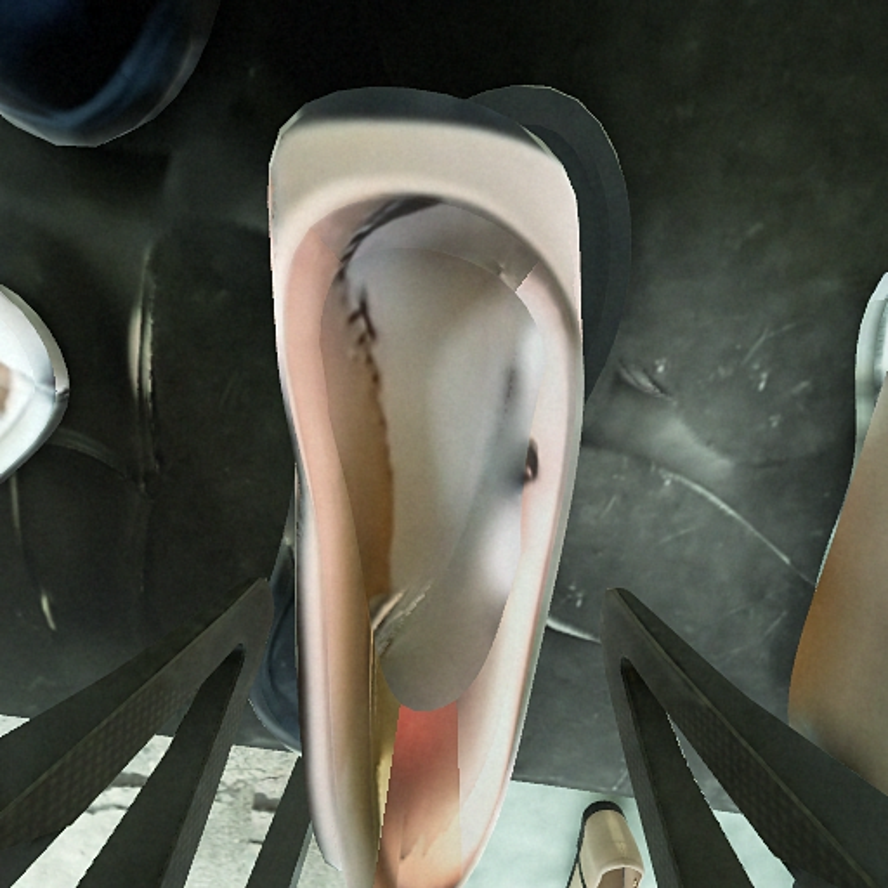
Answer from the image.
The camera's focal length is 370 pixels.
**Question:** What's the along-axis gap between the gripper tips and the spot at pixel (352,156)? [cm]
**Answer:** 3.4 cm

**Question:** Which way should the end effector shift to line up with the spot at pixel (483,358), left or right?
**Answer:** right

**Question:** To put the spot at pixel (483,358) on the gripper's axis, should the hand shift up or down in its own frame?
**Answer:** up

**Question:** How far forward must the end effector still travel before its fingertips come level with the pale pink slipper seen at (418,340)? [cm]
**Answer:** 5.1 cm

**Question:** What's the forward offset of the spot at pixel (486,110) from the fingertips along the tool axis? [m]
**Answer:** 0.043 m

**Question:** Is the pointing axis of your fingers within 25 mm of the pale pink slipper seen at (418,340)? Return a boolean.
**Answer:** false

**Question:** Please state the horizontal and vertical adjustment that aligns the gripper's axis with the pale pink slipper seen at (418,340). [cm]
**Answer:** 0.7 cm left / 5.5 cm up

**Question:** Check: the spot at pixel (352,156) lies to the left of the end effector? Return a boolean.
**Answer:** true

